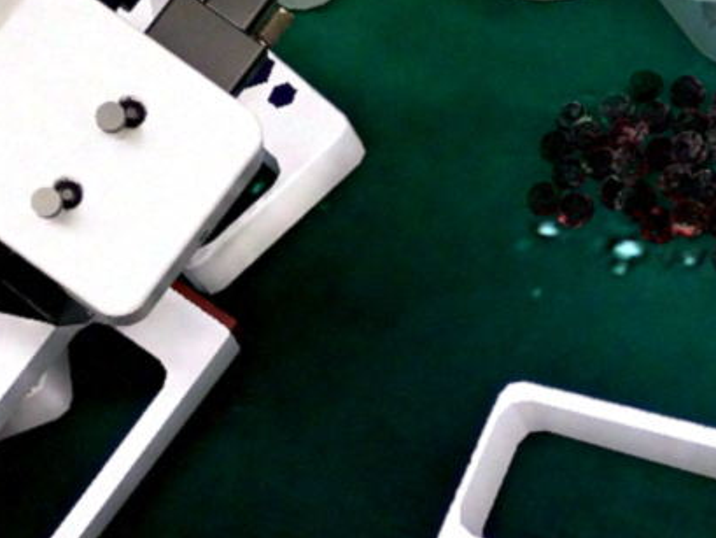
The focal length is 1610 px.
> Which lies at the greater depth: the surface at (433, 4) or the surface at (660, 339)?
the surface at (433, 4)
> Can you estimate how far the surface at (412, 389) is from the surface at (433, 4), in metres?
0.135 m
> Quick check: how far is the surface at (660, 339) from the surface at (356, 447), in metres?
0.086 m
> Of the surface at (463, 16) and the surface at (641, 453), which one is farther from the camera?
the surface at (463, 16)
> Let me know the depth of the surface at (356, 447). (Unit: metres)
0.435 m
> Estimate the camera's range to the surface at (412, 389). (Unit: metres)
0.438 m
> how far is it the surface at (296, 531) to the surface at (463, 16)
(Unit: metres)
0.171 m
